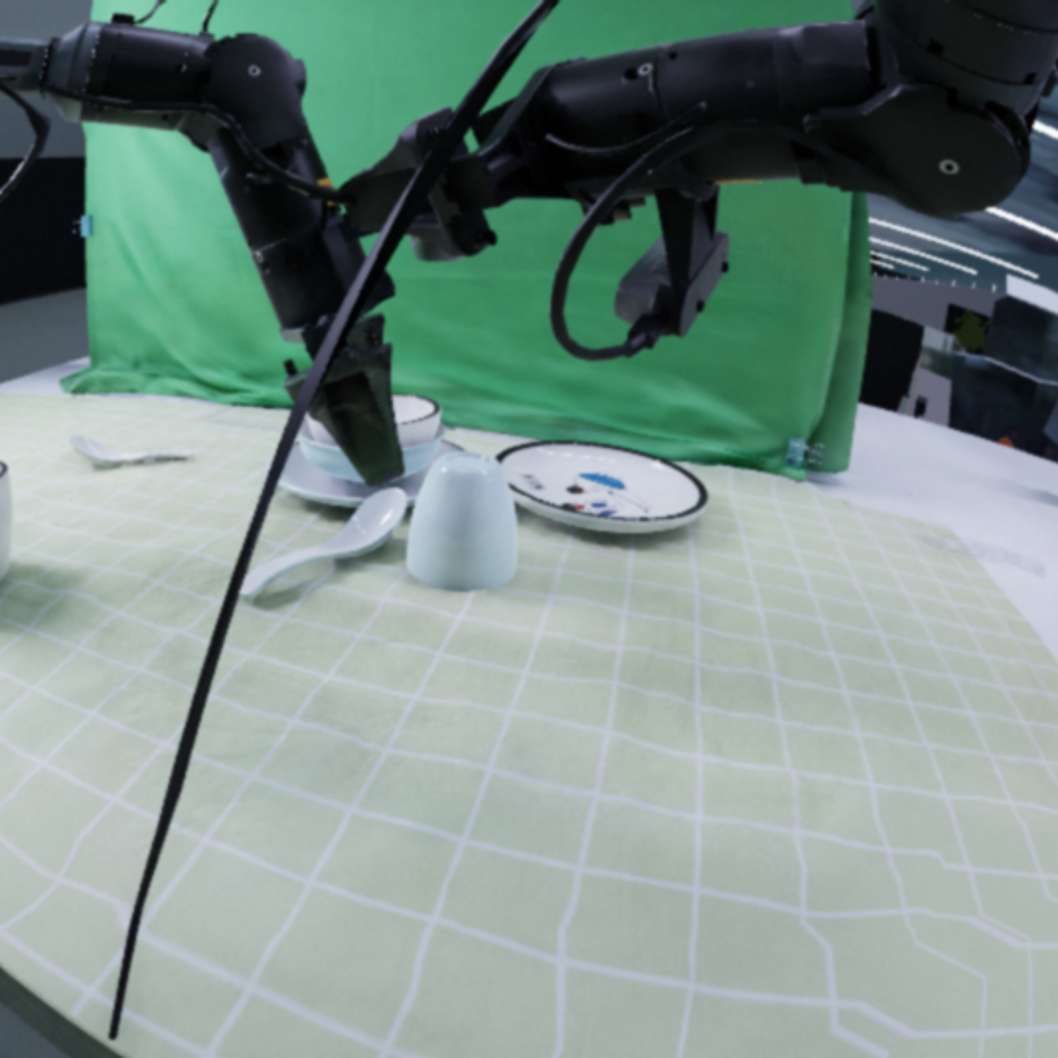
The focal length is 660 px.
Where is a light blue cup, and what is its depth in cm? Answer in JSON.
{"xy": [460, 539], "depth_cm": 39.7}
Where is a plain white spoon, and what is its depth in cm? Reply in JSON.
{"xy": [358, 537], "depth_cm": 46.1}
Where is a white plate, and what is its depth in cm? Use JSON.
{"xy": [575, 474], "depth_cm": 59.3}
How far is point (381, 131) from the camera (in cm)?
62.7
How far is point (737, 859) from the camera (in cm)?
23.3
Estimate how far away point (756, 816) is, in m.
0.253
